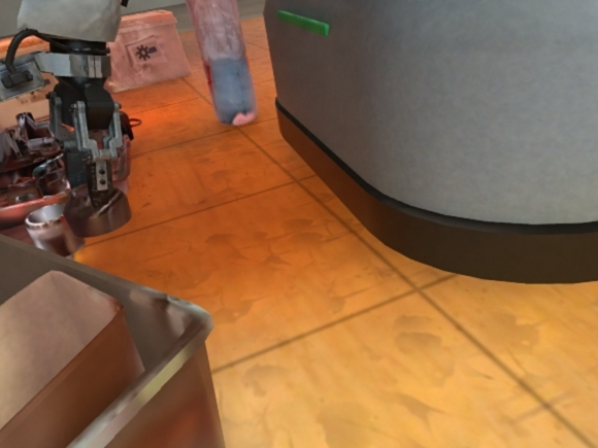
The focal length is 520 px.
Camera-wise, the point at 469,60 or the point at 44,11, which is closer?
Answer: That's the point at 469,60.
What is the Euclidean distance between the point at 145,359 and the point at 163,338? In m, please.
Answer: 0.037 m or so.
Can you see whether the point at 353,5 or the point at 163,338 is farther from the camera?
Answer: The point at 353,5 is the farther one.
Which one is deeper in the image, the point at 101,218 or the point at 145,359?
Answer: the point at 101,218
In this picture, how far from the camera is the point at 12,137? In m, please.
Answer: Somewhere near 0.872 m.
